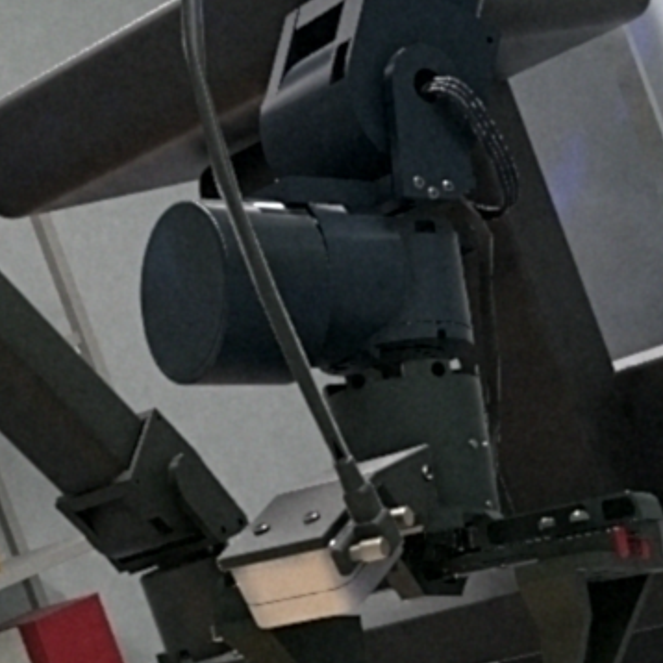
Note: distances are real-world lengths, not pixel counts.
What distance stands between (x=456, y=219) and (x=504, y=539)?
1.276 feet

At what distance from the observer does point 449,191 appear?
666mm

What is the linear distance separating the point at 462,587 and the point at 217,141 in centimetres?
19.5

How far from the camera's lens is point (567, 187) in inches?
45.19

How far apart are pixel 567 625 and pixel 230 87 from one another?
0.903 ft

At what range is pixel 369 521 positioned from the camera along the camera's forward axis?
1.903 feet

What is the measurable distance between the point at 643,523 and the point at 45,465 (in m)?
0.531

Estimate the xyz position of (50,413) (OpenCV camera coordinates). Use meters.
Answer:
(-0.158, 0.046, 1.046)

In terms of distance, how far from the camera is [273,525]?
0.608m

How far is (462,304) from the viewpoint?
675mm

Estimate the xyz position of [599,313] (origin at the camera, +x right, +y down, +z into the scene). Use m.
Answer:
(0.163, -0.010, 1.152)

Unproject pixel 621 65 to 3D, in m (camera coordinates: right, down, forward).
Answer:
(0.168, -0.154, 1.106)

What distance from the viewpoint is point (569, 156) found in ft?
3.751

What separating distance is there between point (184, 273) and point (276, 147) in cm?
8.3

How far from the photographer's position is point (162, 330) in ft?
2.140

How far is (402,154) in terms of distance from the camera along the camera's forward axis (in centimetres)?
65.9

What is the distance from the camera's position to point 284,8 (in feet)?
2.442

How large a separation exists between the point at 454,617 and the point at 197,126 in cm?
32.5
